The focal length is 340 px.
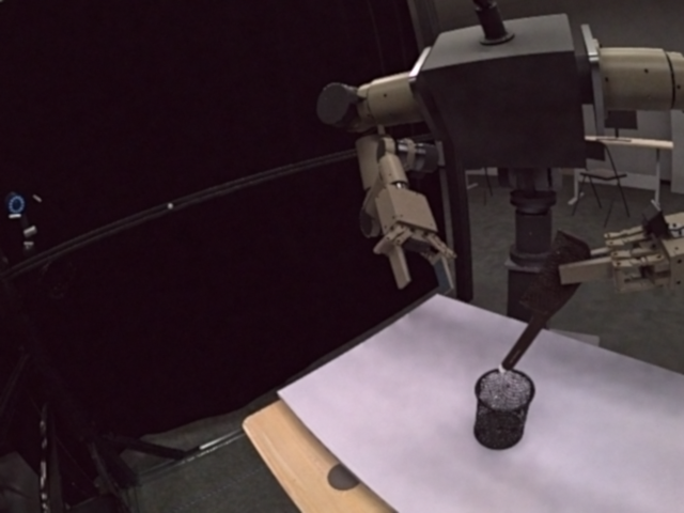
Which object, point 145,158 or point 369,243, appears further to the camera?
point 369,243

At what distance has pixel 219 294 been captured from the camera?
4.128 ft

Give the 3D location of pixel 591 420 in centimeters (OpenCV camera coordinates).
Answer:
(40.4, 26.5, 40.1)

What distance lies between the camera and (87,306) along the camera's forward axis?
41.01 inches

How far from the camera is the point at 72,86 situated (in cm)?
84.0

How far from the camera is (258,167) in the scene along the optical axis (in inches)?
51.46

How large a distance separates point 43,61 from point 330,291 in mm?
1617

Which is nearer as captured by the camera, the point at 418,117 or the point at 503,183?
the point at 418,117

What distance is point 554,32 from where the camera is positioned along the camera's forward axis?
420 millimetres

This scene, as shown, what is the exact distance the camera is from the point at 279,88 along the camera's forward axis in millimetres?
1288

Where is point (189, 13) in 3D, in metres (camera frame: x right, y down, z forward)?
(-0.609, -0.973, 1.021)

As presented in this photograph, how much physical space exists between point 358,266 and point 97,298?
1.188m

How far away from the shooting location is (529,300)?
347 mm

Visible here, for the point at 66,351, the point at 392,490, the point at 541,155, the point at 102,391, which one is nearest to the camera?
the point at 392,490

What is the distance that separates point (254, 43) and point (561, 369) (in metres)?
1.522

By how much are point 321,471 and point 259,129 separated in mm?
1220

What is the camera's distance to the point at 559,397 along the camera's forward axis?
1.546 ft
